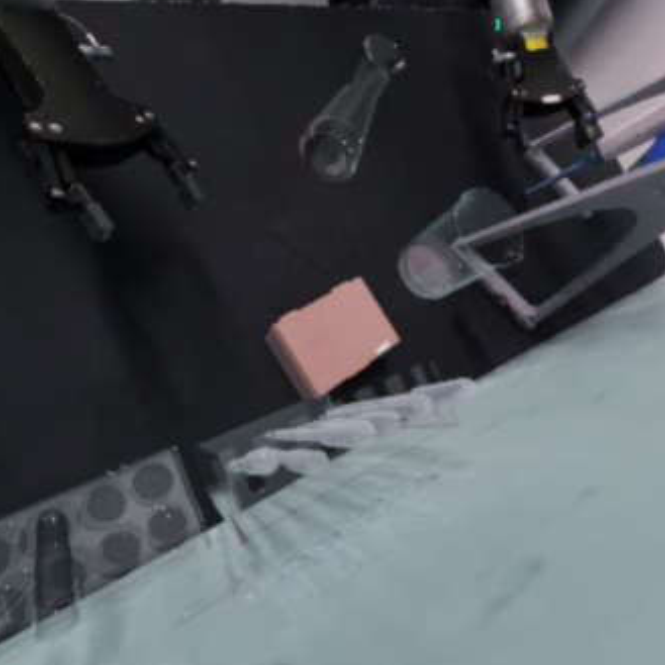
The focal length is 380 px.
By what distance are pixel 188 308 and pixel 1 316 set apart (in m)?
0.159

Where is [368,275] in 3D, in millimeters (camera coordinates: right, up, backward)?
(40, 73, -487)

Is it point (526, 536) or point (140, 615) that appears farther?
point (140, 615)

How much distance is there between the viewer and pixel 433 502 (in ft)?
0.690

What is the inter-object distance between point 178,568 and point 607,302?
732 mm

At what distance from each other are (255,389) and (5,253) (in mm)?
264

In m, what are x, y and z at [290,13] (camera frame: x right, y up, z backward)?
(-0.068, 0.459, -0.547)

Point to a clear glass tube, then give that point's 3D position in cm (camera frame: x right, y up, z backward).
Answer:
(53, 530), at (-18.3, -12.8, -23.1)

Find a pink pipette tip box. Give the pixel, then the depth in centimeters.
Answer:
(344, 334), 38.8 centimeters

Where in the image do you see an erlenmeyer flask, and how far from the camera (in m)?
[348, 122], 0.427 m

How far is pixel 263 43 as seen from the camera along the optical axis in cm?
51.4

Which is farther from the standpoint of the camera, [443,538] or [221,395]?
[221,395]

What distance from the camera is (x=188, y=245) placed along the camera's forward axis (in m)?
0.402

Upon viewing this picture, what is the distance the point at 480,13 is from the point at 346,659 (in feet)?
3.198

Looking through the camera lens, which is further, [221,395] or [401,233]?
[401,233]

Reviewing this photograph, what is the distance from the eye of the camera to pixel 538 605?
0.114 m

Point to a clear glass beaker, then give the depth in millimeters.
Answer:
(465,253), 406 millimeters

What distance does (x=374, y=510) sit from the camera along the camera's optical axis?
0.232 m

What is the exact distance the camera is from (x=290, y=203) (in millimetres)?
467

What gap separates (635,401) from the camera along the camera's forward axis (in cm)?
23.7

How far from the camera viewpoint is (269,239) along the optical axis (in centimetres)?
44.3
